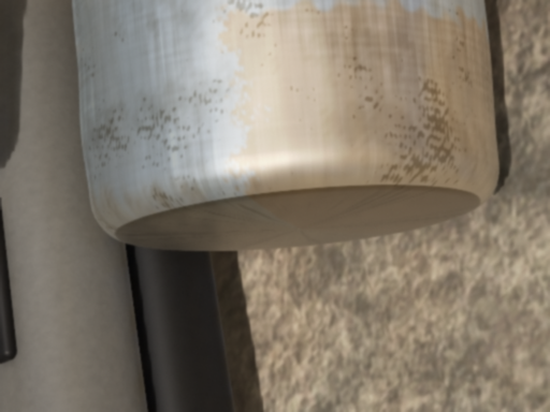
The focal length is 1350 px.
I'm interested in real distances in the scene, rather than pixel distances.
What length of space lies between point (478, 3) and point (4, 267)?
1.071 ft

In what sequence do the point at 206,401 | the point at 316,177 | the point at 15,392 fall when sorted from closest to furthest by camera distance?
1. the point at 316,177
2. the point at 15,392
3. the point at 206,401

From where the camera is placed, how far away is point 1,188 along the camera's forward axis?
0.845m

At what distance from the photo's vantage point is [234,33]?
68.0 cm

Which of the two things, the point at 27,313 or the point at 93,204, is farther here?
the point at 27,313

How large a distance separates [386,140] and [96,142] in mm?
165

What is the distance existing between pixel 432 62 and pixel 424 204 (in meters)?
0.085

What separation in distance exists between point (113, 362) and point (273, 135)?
0.221 metres

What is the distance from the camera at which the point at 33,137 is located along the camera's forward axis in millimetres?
847

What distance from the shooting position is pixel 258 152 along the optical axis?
2.198 feet

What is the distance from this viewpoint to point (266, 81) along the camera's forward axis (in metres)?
0.674

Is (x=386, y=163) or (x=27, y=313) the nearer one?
(x=386, y=163)

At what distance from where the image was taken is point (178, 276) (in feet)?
2.891

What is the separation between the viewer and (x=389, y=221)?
2.590 feet

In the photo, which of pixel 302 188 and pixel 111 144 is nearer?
pixel 302 188

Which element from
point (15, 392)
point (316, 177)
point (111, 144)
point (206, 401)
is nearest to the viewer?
point (316, 177)

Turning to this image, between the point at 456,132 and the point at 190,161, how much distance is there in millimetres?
140

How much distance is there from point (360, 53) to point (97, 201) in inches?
6.68

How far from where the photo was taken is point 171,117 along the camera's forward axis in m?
0.689

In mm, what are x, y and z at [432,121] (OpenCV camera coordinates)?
(81, -43, 694)

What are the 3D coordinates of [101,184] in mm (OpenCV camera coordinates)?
(-94, -12, 732)

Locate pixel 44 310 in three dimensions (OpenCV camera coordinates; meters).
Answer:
(-0.139, 0.063, 0.814)

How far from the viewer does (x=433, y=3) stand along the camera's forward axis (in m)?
0.710
